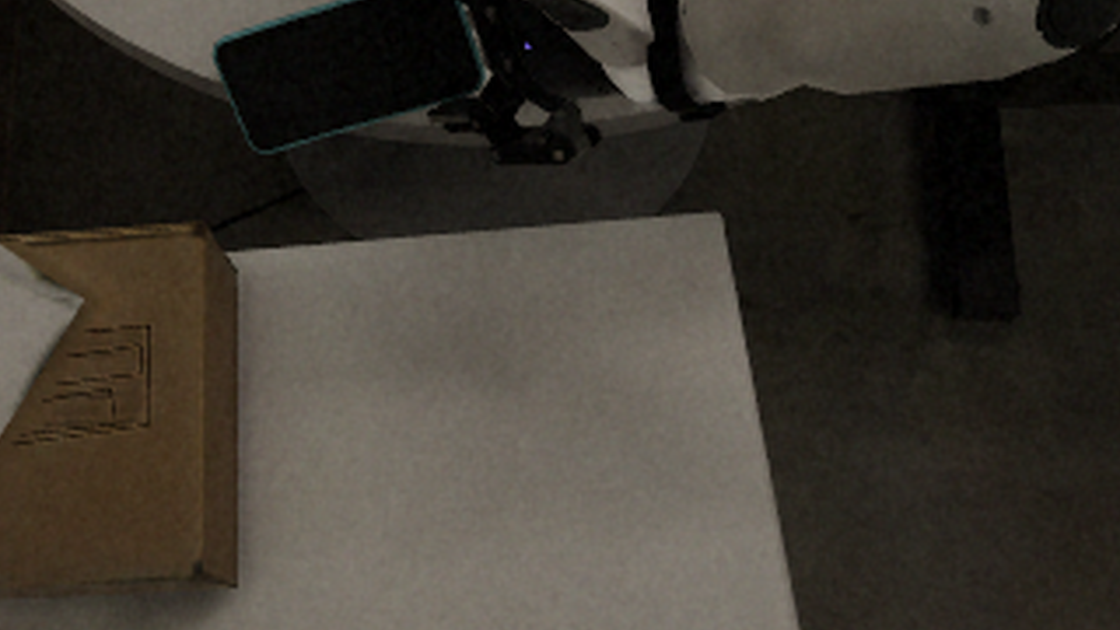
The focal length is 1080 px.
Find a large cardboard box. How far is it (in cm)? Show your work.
Position in the image: (148, 505)
Endpoints: (61, 231), (61, 597)
Span in the image = 597 − 231 = 366 px
True span ≈ 18.6 cm
Depth = focal length × true span ÷ span in the image = 1080 × 18.6 ÷ 366 = 54.9 cm
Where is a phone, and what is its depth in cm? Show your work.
Position in the image: (281, 110)
Endpoints: (330, 3), (368, 125)
Span in the image = √((368 − 330)² + (125 − 3)²) = 128 px
True span ≈ 7.0 cm
Depth = focal length × true span ÷ span in the image = 1080 × 7.0 ÷ 128 = 59.1 cm
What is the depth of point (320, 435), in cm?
60.6
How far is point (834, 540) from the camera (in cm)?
127.2
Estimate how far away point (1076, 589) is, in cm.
123.5
